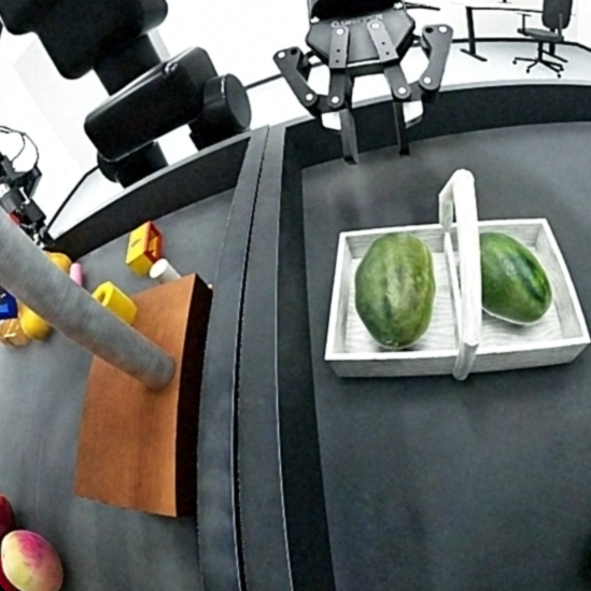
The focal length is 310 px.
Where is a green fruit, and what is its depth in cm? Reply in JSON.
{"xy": [407, 318], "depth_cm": 19.0}
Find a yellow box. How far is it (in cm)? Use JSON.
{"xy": [140, 243], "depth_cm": 36.6}
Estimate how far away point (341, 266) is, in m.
0.247
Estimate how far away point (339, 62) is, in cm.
17.5
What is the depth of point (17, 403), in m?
0.305
